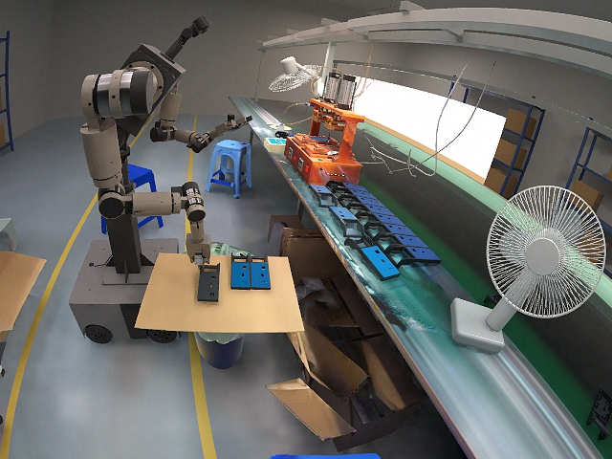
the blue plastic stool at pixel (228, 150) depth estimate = 257.5 cm
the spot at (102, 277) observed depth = 114.4 cm
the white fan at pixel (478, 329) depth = 64.7 cm
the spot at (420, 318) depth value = 71.8 cm
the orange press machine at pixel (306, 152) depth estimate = 139.1 cm
